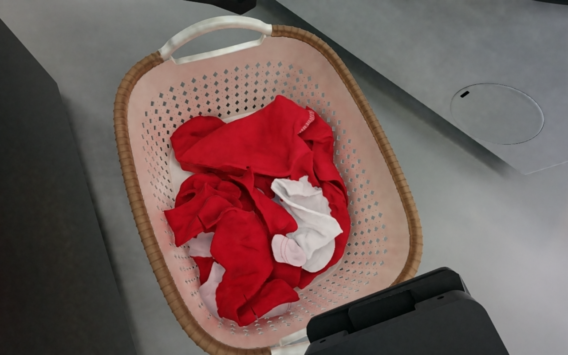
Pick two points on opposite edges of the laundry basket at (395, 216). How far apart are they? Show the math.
Actual size ~ 24.1 cm
Edges: (140, 237), (382, 129)
Size in the image = sqrt((382 - 140)**2 + (237 - 129)**2) = 265 px
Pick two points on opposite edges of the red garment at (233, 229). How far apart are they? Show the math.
Actual size ~ 17.2 cm
Edges: (206, 173), (276, 315)
Size in the image = sqrt((276 - 206)**2 + (315 - 173)**2) = 158 px
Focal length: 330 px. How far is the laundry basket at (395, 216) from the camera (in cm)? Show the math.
Distance from the camera = focal length * actual size / size in the image = 330 * 24.1 / 265 = 30.0 cm
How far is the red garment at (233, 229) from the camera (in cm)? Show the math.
Distance from the camera = focal length * actual size / size in the image = 330 * 17.2 / 158 = 35.9 cm
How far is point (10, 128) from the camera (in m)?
0.250
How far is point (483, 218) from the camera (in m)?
0.495
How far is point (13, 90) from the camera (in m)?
0.278
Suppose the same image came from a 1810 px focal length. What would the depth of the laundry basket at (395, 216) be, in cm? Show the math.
Distance from the camera = focal length * actual size / size in the image = 1810 * 24.1 / 265 = 164.6 cm
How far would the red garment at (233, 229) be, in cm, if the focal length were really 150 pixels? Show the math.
Distance from the camera = focal length * actual size / size in the image = 150 * 17.2 / 158 = 16.3 cm
